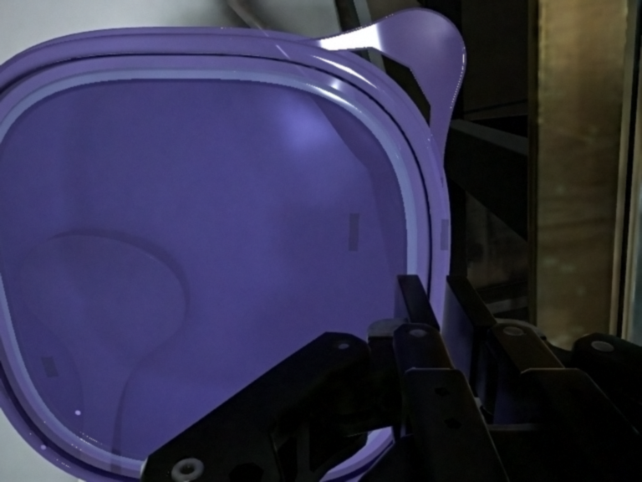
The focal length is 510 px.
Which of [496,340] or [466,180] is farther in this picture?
[466,180]

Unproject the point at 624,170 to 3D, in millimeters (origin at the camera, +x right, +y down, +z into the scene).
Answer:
(254, -59, 432)

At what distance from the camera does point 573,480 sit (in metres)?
0.082

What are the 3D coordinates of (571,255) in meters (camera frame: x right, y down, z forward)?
(0.227, 0.013, 0.468)

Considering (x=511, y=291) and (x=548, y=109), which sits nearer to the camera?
(x=548, y=109)

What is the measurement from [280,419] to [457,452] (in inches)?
1.31

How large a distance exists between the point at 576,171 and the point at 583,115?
4.7 cm

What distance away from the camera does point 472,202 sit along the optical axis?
1.187m

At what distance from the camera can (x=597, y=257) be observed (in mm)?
467

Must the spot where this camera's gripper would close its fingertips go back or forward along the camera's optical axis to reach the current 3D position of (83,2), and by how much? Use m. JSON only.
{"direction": "forward", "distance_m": 0.063}

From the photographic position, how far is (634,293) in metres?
0.436

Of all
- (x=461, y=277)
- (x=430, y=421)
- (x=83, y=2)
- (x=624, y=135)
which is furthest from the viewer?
(x=624, y=135)

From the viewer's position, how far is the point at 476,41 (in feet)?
3.573

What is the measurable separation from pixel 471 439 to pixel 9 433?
30.8 cm

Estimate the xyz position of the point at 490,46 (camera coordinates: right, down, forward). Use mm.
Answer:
(359, -412, 1092)

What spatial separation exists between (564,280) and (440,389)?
0.431 meters

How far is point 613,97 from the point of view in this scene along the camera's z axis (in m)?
0.426

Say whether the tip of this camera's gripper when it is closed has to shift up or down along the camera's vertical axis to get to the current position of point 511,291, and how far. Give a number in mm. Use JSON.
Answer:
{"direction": "down", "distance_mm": 101}

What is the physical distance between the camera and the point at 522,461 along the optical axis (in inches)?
3.40

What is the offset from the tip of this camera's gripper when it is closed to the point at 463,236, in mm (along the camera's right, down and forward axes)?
(262, -30, 904)

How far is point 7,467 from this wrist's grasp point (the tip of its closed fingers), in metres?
0.283

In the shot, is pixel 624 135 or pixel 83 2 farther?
pixel 624 135

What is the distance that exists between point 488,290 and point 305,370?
1205 millimetres

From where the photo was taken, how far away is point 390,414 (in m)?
0.122

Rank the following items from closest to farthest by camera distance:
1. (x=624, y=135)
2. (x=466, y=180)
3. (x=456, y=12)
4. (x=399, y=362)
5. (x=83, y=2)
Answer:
(x=399, y=362), (x=83, y=2), (x=624, y=135), (x=466, y=180), (x=456, y=12)

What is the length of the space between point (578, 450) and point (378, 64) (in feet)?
0.943

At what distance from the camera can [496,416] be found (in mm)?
119
